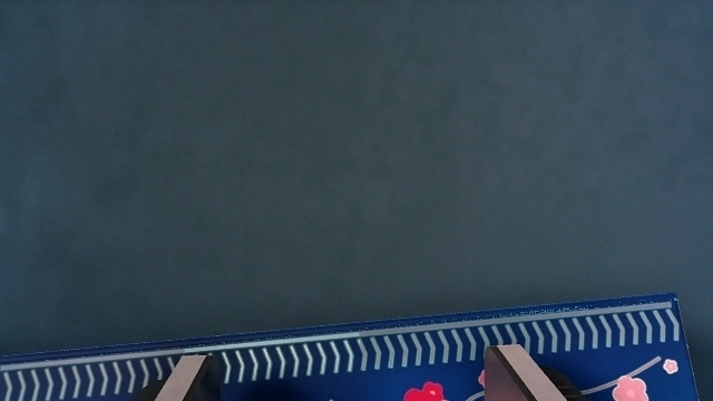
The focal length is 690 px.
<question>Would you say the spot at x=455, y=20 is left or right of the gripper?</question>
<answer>right</answer>
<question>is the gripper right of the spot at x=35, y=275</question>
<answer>yes</answer>
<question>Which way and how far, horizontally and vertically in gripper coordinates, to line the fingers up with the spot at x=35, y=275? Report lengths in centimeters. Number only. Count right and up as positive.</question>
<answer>(-8.6, 1.5)</answer>
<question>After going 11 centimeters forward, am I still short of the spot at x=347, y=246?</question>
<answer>no</answer>
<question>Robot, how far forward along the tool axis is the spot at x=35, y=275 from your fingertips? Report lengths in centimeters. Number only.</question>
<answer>4.7</answer>
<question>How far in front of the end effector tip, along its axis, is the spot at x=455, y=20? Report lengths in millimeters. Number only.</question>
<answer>45</answer>
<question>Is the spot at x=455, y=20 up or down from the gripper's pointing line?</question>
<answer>up</answer>
